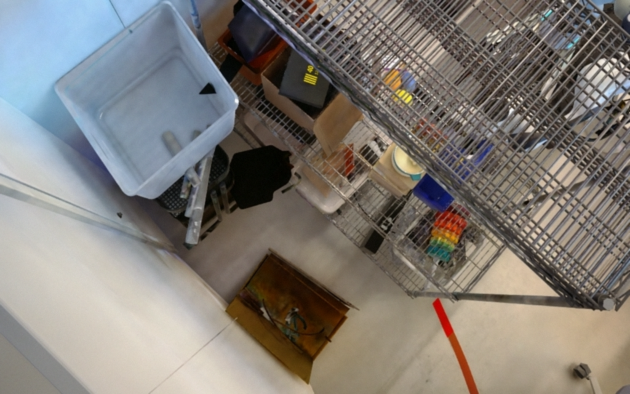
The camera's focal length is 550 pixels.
Measured from the camera, is point <457, 383> farther than point <168, 89>? (yes/no)

Yes

How far does point <626, 119> lie from the point of view of this shot?

Seen from the camera, point <626, 119> lies at a depth of 1.23m.

Is the plastic tub located at <128, 119> less than 1.2m out from the lens? (yes/no)

No

Can you measure point <387, 344> to the plastic tub located at <128, 119>?

The Euclidean distance from point <387, 344> to the plastic tub located at <128, 119> measures 1.61m.

If I'm looking through this camera, how far away is point <231, 44>?

The range from the camera to point <231, 44> is 1.95m.

Give me the depth of point <387, 344>.

From the lens, point <387, 344> is about 2.69m away.

Camera distance of point <189, 87>?

Seen from the camera, point <189, 87> lies at a depth of 1.98m.

